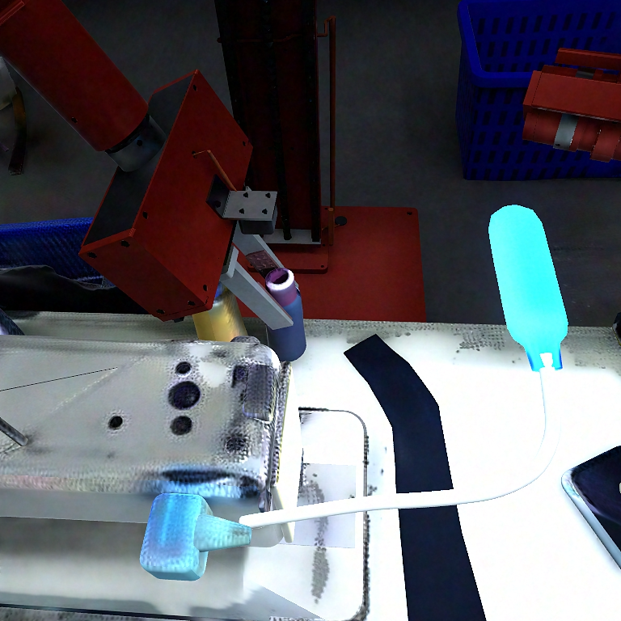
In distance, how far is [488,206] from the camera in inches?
63.99

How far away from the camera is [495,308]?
1.403m

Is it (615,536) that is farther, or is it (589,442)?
(589,442)

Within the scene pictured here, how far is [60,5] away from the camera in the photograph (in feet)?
0.924

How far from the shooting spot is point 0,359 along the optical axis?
11.98 inches

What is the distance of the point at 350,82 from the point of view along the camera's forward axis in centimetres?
204.5

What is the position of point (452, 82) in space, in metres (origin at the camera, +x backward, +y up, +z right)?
(-2.019, 0.846, 0.527)

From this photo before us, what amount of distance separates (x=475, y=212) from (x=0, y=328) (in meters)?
1.385

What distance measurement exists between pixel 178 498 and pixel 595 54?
0.456 m

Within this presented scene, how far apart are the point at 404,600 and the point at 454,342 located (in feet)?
0.793

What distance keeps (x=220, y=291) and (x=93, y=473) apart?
0.220 m

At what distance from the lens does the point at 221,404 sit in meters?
0.281

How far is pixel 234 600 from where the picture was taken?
41.4 centimetres

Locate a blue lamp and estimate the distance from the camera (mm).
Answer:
[513,235], 250 mm

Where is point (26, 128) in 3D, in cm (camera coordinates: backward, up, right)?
(-191.9, 64.1, -100.4)

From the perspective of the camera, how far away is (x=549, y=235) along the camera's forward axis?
154.7cm

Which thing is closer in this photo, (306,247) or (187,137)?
(187,137)

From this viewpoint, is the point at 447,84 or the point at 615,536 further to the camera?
the point at 447,84
